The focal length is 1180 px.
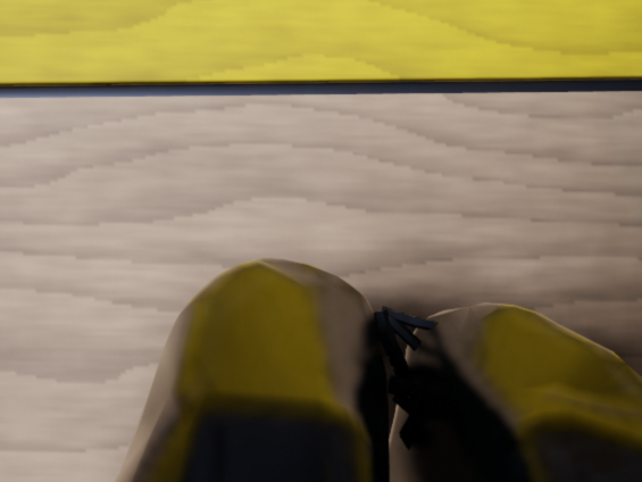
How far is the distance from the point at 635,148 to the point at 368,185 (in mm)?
25

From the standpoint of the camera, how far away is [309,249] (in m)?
0.11

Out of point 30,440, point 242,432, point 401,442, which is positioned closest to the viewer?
point 242,432

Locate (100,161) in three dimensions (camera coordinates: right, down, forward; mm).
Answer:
(-20, -7, 108)

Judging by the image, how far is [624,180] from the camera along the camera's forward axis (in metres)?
0.11

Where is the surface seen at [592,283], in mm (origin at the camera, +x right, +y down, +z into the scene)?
(25, 4, 109)

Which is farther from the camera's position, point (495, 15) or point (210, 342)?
point (495, 15)

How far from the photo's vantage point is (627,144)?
4.33 inches

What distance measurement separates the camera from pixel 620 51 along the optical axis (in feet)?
0.36

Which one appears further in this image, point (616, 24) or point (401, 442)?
point (616, 24)

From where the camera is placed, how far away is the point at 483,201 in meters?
0.11

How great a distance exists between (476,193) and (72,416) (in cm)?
4.2

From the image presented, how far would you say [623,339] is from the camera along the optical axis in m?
0.11

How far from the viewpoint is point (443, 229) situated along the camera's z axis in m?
0.11

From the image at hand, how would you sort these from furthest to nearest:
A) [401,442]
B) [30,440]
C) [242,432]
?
1. [30,440]
2. [401,442]
3. [242,432]

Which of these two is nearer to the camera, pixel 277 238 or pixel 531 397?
pixel 531 397

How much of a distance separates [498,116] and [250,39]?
2.4 cm

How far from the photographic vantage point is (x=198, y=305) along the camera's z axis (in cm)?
6.6

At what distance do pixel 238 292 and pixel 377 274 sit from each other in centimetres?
4.2

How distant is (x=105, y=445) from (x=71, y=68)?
0.04 metres

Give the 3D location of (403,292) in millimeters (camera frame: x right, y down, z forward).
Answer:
(8, 5, 108)

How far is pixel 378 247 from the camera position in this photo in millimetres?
109
